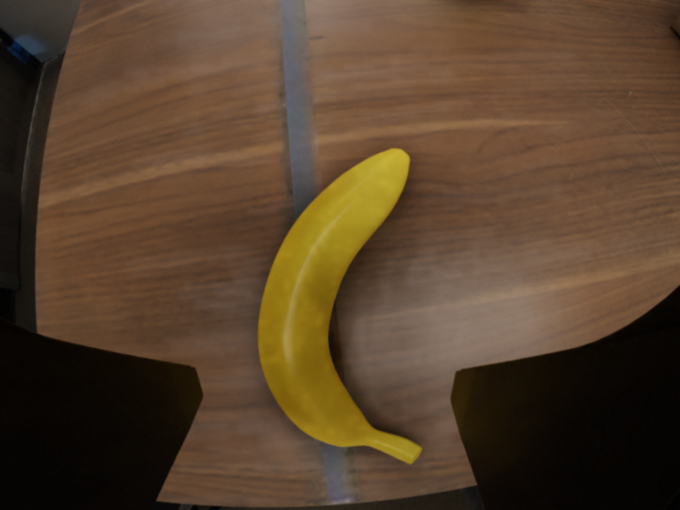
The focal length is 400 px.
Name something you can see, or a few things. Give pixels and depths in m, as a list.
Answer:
- yellow banana (306, 263): 0.188 m

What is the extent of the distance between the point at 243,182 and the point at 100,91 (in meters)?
0.161

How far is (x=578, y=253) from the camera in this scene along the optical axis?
0.211m

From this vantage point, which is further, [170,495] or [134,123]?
[134,123]

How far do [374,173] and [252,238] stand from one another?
0.082 metres

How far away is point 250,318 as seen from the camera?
22.2 cm

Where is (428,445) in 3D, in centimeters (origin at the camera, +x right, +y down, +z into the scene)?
(5.0, 10.8, 20.3)

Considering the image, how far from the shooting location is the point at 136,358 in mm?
74

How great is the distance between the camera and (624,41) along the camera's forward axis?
0.753 ft

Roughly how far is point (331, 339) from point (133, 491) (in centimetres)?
15.5

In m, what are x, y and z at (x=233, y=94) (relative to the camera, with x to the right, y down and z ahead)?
(-0.072, -0.108, 0.245)

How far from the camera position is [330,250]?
7.53 inches

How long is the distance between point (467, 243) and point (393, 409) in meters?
0.103

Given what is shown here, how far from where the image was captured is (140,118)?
0.249m

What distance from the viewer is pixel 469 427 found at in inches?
3.46

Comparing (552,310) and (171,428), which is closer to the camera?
(171,428)

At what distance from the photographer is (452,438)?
0.202 m
